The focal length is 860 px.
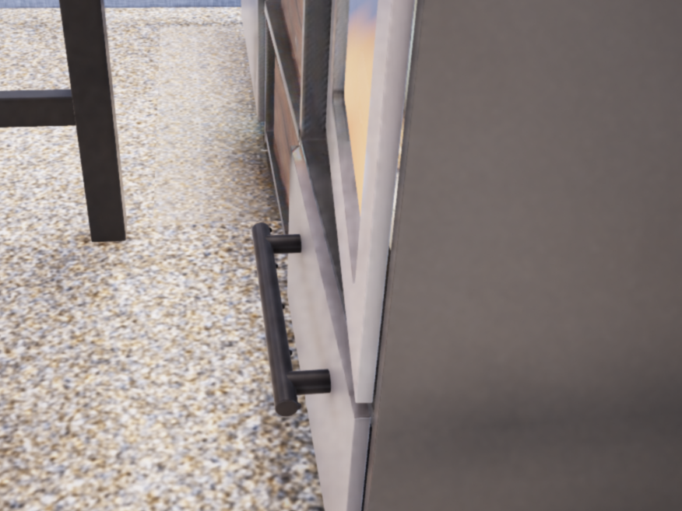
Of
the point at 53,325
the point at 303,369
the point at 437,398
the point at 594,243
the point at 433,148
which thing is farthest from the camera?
the point at 53,325

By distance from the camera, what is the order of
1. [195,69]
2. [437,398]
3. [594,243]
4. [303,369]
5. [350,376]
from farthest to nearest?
1. [195,69]
2. [303,369]
3. [350,376]
4. [437,398]
5. [594,243]

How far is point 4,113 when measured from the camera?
80.1cm

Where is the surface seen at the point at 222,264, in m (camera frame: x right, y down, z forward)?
(-0.120, 0.009, 0.869)

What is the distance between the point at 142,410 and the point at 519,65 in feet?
1.540

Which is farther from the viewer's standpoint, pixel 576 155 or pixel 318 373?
pixel 318 373

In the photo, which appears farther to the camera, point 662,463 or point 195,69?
point 195,69

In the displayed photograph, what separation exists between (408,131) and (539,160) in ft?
0.195

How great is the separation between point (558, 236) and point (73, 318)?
0.528 meters

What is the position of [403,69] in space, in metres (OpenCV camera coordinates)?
(0.025, -0.074, 0.346)

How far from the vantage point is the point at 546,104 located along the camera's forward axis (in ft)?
1.149

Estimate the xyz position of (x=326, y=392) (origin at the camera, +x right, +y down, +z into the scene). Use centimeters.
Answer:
(-0.9, 8.6, 53.9)

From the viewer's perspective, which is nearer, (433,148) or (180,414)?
(433,148)

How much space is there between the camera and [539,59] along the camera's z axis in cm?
33.8

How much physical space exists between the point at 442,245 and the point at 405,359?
67mm

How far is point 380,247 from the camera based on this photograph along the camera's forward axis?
0.395 m

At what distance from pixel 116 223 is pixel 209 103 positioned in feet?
1.147

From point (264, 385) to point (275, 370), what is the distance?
0.192m

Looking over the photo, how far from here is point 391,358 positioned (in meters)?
0.417

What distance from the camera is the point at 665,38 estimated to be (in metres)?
0.342

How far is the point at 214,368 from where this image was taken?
742mm

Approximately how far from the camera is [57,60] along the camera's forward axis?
1270 millimetres

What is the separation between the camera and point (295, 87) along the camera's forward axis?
78.6cm
